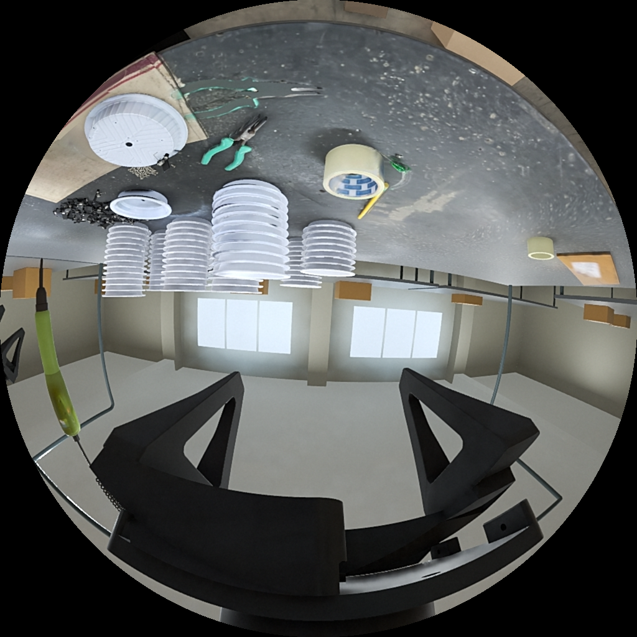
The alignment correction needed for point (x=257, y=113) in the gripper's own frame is 8 centimeters to the left and 24 centimeters up.
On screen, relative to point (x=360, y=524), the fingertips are higher.
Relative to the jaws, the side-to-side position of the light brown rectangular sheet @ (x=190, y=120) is 17 centimeters to the left.
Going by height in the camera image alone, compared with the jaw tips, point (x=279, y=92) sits higher.
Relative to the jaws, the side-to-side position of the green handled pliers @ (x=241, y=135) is 11 centimeters to the left.
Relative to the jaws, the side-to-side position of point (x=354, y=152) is 5 centimeters to the right.
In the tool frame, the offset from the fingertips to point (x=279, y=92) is 5 centimeters to the left, 25 centimeters up and 16 centimeters forward.
